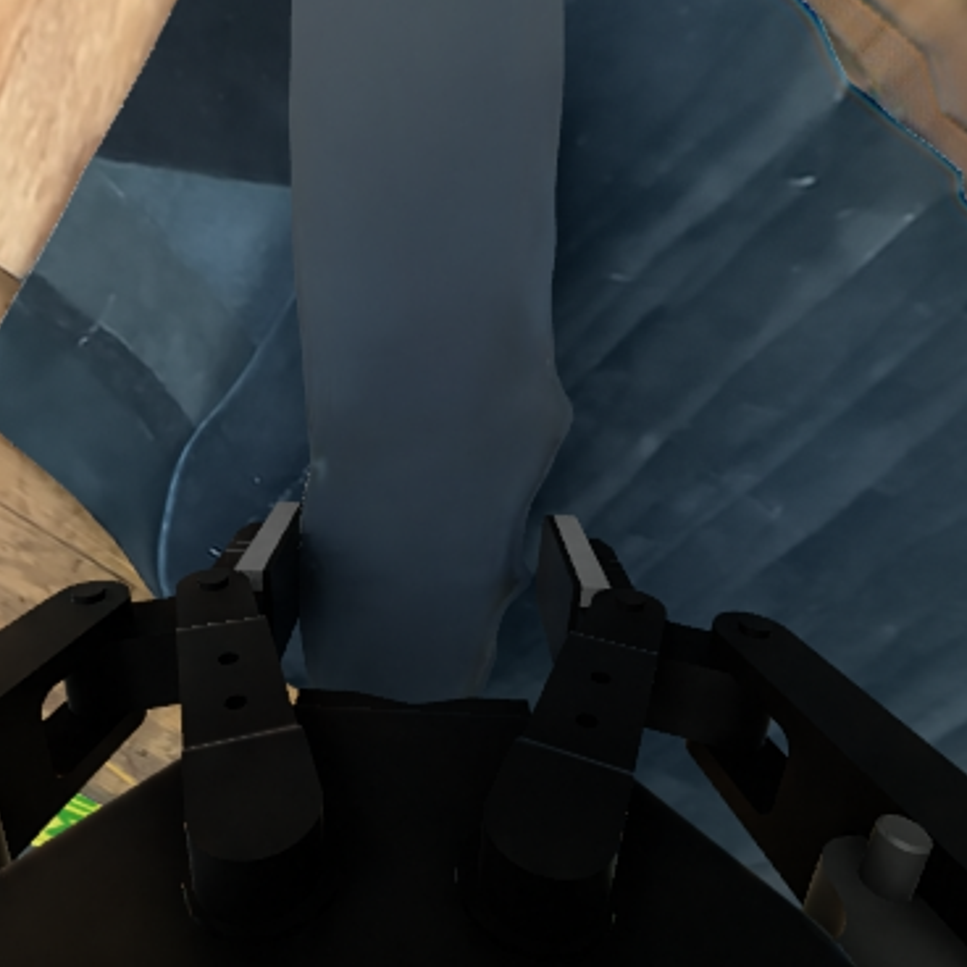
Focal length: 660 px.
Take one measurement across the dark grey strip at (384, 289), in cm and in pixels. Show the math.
Actual span ≈ 5.0 cm
Endpoints: (294, 291), (551, 286)
Span in the image = √((551 - 294)² + (291 - 286)²) = 257 px
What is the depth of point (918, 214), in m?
0.165
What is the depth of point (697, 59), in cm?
15.0
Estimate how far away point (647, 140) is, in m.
0.155
